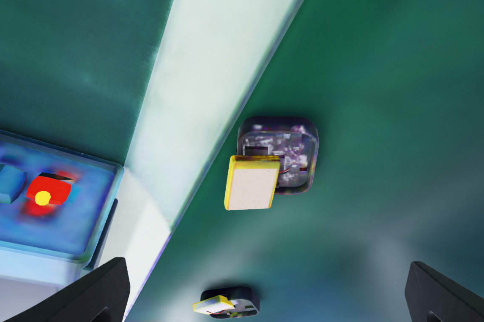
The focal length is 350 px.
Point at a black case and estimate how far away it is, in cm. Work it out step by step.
Pixel: (213, 307)
Endpoints: (192, 306), (259, 299)
Size in pixels = sqrt((259 - 192)^2 + (306 - 299)^2) = 67 px
Actual size: about 6.3 cm
Depth = focal length * actual size / size in pixels = 350 * 6.3 / 67 = 32.9 cm
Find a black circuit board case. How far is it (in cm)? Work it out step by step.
Pixel: (262, 173)
Endpoints: (229, 158), (314, 170)
Size in pixels = sqrt((314 - 229)^2 + (170 - 158)^2) = 86 px
Actual size: about 4.7 cm
Depth = focal length * actual size / size in pixels = 350 * 4.7 / 86 = 19.1 cm
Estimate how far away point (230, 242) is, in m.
0.268
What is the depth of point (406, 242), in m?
0.264
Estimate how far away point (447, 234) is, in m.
0.256
